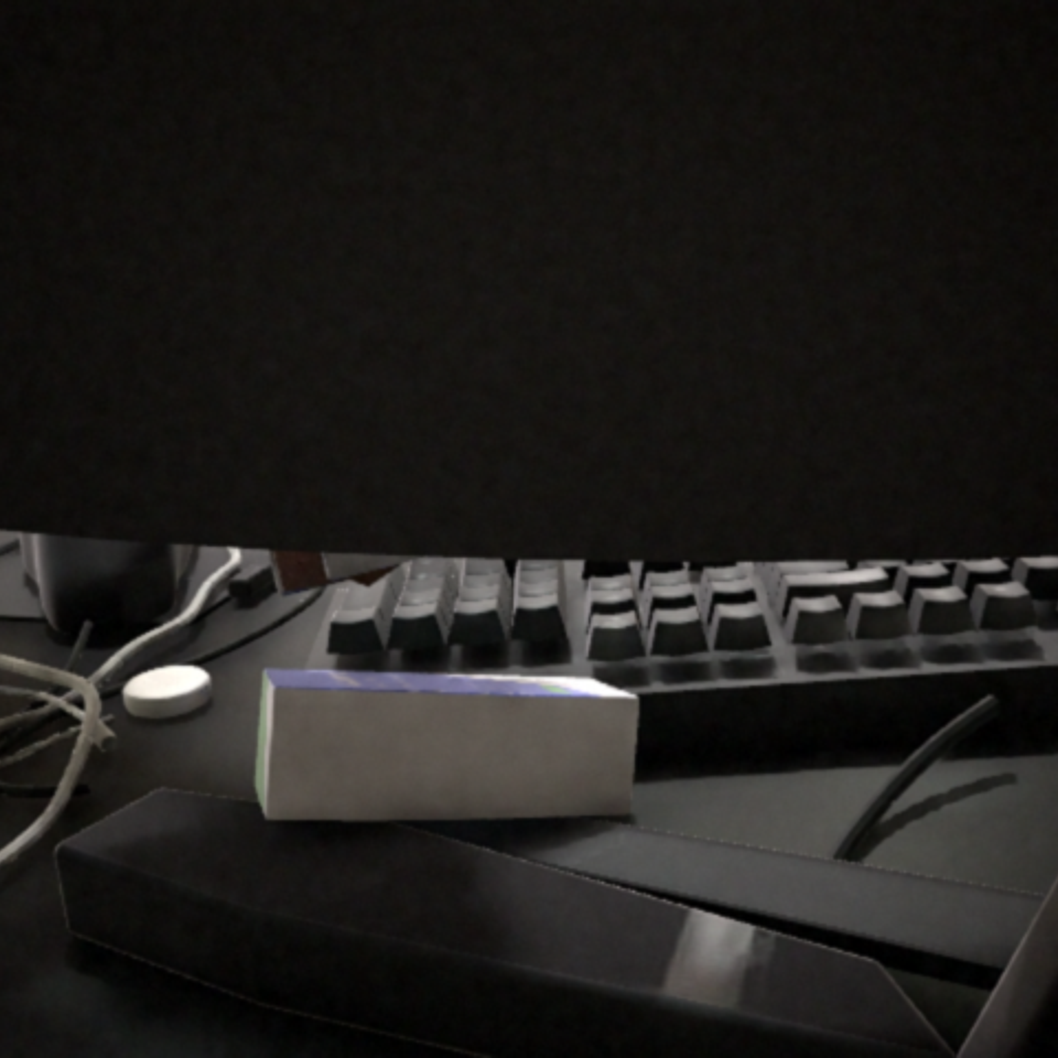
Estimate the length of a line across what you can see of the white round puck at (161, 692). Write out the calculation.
Actual size ≈ 2.8 cm
Opposite edges: (123, 699), (211, 684)
Apparent size = sqrt((211 - 123)^2 + (699 - 684)^2) = 89 px
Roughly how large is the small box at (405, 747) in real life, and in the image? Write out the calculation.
Actual size ≈ 9.9 cm
Opposite edges: (258, 743), (634, 754)
Apparent size = sqrt((634 - 258)^2 + (754 - 743)^2) = 376 px
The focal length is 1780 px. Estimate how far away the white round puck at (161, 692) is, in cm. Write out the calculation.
Distance = focal length * actual size / apparent size = 1780 * 2.8 / 89 = 56.0 cm
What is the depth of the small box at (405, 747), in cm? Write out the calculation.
Distance = focal length * actual size / apparent size = 1780 * 9.9 / 376 = 46.9 cm
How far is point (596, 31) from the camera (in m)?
0.293
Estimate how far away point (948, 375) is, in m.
0.308
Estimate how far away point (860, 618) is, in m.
0.532
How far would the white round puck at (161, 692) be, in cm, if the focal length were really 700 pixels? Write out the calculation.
Distance = focal length * actual size / apparent size = 700 * 2.8 / 89 = 22.0 cm
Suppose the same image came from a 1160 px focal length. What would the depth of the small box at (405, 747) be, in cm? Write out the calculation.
Distance = focal length * actual size / apparent size = 1160 * 9.9 / 376 = 30.5 cm
